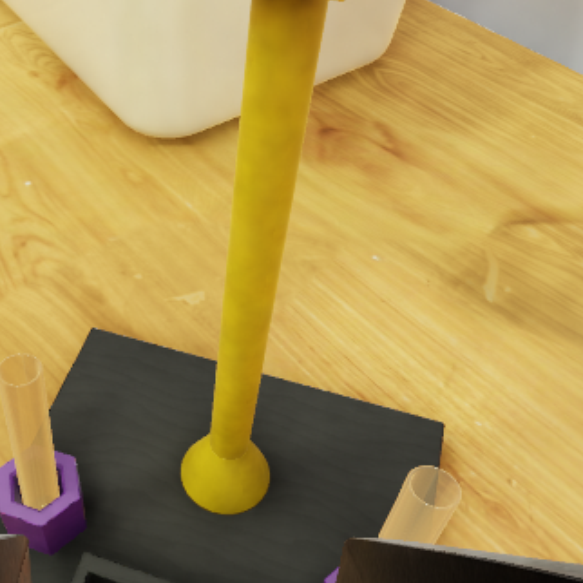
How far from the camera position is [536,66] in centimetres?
48.3

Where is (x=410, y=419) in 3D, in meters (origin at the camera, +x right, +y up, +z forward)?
(0.042, -0.049, 0.281)

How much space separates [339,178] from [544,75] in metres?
0.163

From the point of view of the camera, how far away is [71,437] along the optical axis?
0.831 feet

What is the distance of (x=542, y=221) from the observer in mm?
386

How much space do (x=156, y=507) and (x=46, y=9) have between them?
1.011 feet

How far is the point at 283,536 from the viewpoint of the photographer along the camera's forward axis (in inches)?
9.50

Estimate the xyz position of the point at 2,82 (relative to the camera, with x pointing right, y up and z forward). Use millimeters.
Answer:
(-177, 128, 420)

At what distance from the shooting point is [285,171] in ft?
0.484

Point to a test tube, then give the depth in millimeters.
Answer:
(426, 498), 188 millimeters

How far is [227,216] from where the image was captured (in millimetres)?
363

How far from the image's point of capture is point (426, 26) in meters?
0.505

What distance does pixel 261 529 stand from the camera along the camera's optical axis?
242 mm

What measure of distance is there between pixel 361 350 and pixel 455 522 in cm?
8.0
